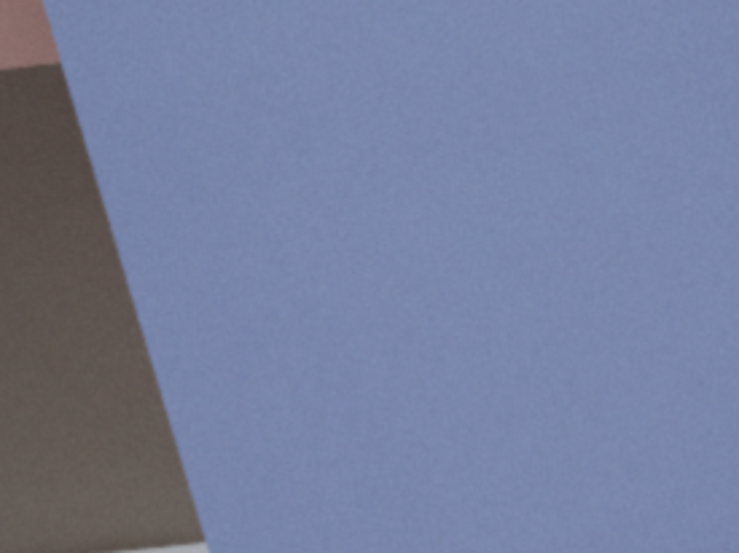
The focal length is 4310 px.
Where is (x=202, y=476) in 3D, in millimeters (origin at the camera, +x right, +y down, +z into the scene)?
(-14, 17, 358)

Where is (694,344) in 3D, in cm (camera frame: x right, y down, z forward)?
(2.7, 0.6, 35.7)

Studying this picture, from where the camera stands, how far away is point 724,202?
361 millimetres

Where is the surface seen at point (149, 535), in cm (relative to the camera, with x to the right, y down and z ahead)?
(-3.5, 4.1, 68.8)

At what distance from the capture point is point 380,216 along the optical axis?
0.363 metres

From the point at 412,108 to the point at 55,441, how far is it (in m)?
0.244

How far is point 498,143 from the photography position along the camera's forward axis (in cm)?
36.4

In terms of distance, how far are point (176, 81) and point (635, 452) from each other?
0.168 feet

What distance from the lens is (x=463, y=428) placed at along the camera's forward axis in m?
0.357

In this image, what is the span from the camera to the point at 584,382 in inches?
14.07

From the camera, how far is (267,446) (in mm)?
358

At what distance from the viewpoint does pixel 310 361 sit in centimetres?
36.0

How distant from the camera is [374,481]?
356 millimetres

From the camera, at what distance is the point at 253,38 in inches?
14.53
